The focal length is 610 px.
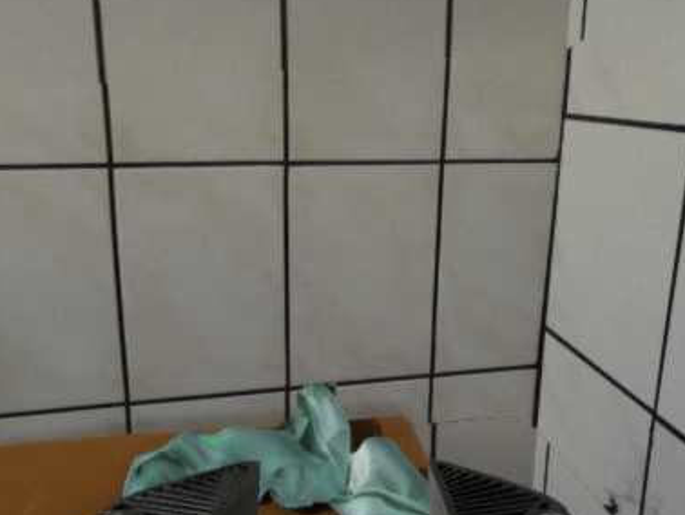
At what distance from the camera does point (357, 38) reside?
768mm

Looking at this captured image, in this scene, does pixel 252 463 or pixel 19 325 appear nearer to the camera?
pixel 252 463

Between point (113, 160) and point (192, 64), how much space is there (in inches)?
6.08

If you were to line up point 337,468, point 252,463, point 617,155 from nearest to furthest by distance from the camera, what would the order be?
1. point 252,463
2. point 337,468
3. point 617,155

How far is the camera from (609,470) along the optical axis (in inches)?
31.00

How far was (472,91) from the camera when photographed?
0.812 m

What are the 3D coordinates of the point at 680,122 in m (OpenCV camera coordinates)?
(0.354, -0.141, 0.613)

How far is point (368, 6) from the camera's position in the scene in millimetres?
759

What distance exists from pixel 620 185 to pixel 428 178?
0.248 metres

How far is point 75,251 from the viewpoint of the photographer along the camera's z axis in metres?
0.784

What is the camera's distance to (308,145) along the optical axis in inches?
31.34

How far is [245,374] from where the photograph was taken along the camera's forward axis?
86.9cm

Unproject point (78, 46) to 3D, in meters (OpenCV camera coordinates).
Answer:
(-0.310, -0.250, 0.719)

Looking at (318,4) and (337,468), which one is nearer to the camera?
(337,468)

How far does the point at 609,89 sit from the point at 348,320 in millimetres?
460

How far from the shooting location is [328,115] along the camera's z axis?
31.07 inches

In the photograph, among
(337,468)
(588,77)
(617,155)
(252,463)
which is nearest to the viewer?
(252,463)

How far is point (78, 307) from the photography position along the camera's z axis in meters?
0.805

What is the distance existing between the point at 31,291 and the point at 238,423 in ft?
1.068

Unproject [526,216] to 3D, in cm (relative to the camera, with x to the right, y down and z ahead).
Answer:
(27.0, -6.0, 87.7)

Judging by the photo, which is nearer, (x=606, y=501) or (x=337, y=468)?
(x=337, y=468)

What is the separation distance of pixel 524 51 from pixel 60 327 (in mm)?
715

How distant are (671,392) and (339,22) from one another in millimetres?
584
